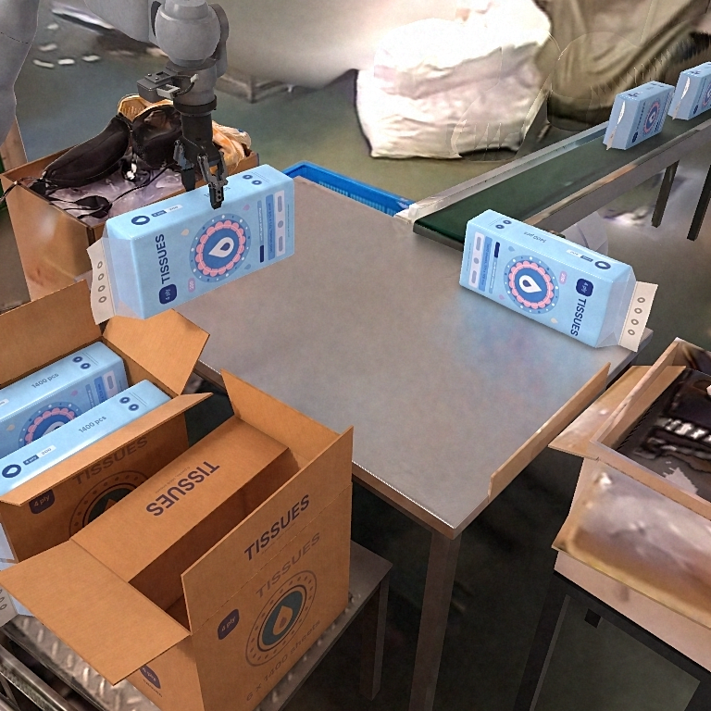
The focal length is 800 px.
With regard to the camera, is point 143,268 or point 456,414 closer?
point 143,268

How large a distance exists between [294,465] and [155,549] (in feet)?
0.947

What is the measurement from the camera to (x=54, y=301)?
4.890 ft

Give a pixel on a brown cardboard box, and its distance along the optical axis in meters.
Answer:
(247, 512), 1.572 meters

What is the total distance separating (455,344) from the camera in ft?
5.307

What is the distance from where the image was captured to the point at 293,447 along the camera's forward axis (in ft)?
4.422

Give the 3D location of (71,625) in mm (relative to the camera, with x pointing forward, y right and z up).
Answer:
(1048, -370, -352)

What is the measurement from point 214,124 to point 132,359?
2.677ft

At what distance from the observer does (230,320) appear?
5.451ft

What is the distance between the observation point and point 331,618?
147.3cm

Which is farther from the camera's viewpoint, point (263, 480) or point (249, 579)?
point (263, 480)

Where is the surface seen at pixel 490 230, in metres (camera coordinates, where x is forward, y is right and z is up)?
(1.659, 0.278, 0.259)

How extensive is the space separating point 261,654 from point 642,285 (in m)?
0.959

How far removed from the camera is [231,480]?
129.9cm

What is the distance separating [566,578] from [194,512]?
2.330 feet

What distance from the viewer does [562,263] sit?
5.161 ft

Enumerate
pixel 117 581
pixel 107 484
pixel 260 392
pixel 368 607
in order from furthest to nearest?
1. pixel 368 607
2. pixel 107 484
3. pixel 260 392
4. pixel 117 581

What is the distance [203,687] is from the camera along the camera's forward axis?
1167 mm

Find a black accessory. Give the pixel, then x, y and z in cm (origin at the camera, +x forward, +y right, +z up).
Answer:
[153, 145], at (195.4, -49.2, 51.0)
